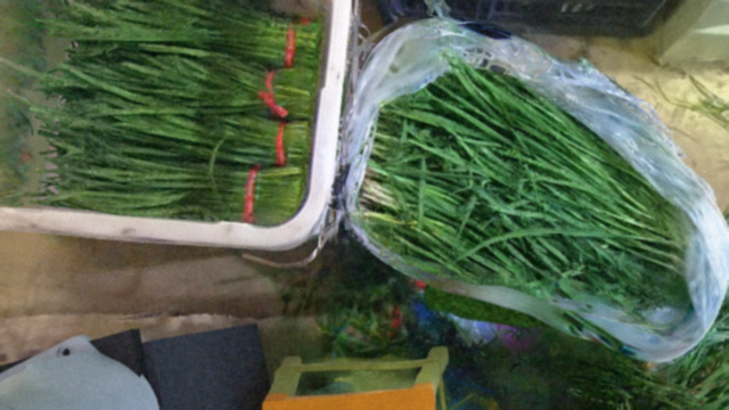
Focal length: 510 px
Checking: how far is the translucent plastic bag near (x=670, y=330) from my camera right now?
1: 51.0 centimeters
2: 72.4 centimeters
2
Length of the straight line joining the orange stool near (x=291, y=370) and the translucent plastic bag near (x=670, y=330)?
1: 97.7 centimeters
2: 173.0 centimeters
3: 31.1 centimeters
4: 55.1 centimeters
4
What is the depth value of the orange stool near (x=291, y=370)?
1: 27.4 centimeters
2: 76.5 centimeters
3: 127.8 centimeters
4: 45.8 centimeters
2
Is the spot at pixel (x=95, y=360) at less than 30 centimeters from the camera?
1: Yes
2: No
2
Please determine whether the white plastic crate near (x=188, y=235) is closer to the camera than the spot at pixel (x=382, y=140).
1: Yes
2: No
1
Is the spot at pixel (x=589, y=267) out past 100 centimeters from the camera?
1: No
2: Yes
1
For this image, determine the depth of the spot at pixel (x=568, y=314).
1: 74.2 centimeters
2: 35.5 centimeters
1
